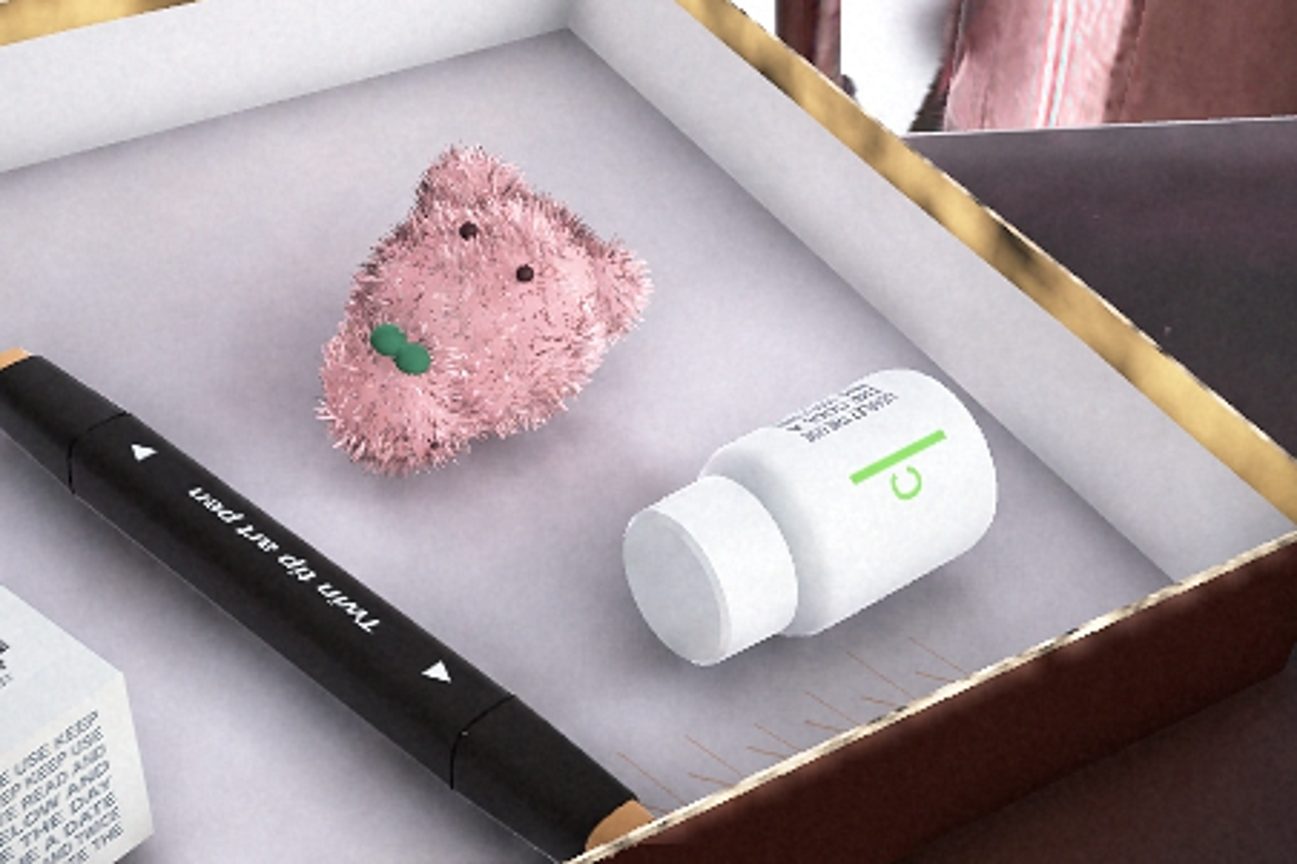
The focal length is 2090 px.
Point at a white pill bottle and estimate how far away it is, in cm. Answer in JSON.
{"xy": [784, 529], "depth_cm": 31.9}
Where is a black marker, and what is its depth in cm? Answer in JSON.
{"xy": [185, 495], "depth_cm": 33.6}
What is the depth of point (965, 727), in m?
0.29
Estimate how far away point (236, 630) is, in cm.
33.6
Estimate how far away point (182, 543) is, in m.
0.33
